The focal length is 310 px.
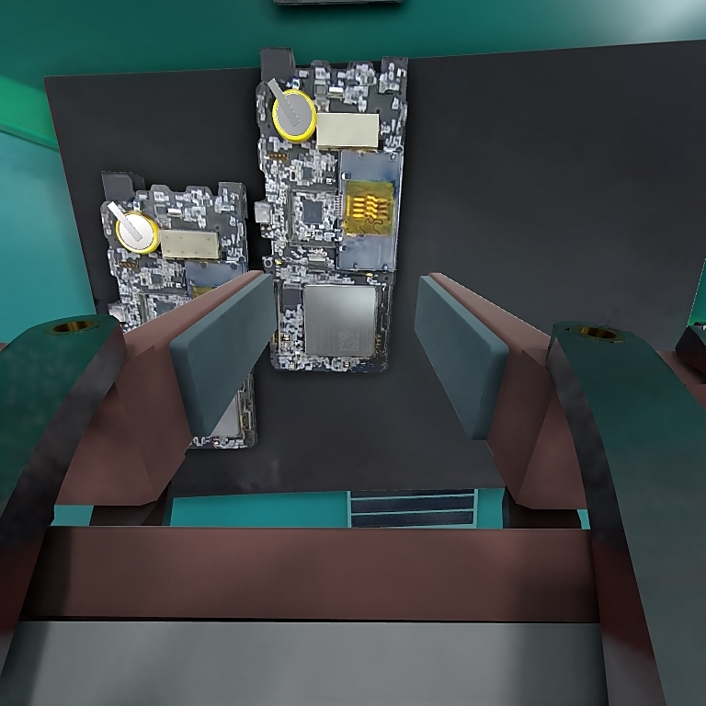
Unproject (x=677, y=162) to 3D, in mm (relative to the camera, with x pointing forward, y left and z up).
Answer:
(159, -166, 98)

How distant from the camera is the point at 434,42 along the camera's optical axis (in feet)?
0.548

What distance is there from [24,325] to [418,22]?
11.63 inches

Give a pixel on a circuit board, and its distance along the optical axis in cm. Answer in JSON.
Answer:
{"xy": [342, 300], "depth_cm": 17.4}

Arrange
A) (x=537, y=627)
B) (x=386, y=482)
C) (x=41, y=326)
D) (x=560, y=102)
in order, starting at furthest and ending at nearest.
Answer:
(x=386, y=482), (x=560, y=102), (x=41, y=326), (x=537, y=627)

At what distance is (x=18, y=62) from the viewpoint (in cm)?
16.4

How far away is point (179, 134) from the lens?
0.532 ft

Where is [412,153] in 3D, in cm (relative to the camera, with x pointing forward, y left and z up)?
(16.3, -3.1, 10.5)

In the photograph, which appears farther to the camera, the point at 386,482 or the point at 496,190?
the point at 386,482

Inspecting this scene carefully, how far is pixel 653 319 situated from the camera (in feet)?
0.588

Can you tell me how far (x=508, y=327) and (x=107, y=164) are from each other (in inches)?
8.48

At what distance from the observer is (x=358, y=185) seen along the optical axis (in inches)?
6.17

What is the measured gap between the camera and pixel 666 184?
162 mm

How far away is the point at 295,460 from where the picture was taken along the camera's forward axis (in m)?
0.210

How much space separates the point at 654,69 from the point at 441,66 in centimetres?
10.2

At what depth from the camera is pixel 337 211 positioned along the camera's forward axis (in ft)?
0.535

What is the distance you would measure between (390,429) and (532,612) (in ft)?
0.629

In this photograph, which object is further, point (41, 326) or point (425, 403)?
point (425, 403)
